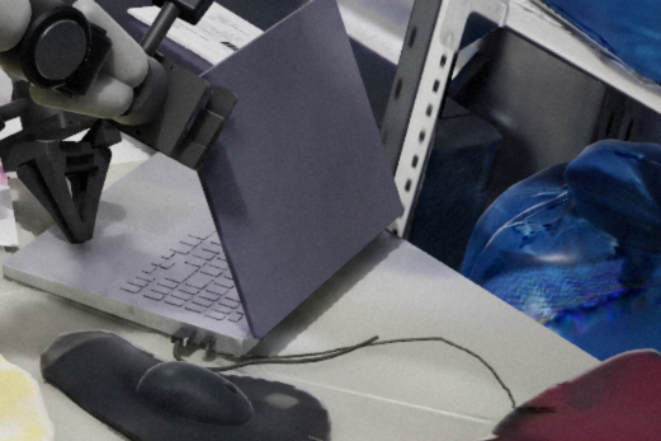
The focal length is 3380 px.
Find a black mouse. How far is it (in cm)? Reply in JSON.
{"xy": [163, 384], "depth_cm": 261.2}
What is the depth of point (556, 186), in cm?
312.7
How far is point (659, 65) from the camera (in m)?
2.822
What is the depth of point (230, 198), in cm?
271.6
